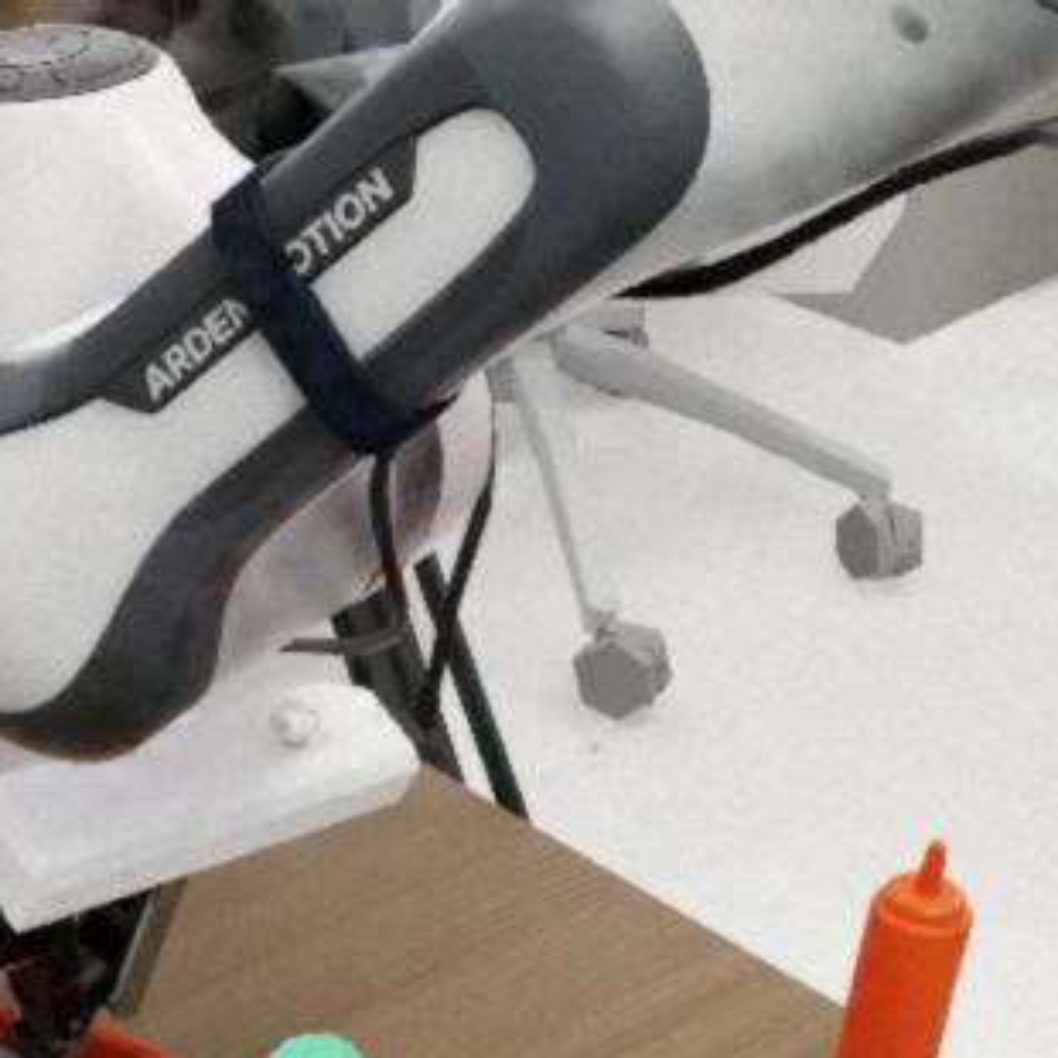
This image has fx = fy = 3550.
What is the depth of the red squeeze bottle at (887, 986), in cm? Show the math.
Real size ≈ 3.4 cm
Edges: (854, 978), (951, 1002)
Size in the image = √((951 − 854)² + (1002 − 978)²) = 100 px
Distance = focal length × real size ÷ size in the image = 3550 × 3.4 ÷ 100 = 120.7 cm
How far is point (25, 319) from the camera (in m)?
0.911
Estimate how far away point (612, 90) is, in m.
0.714
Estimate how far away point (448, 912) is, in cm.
134.6
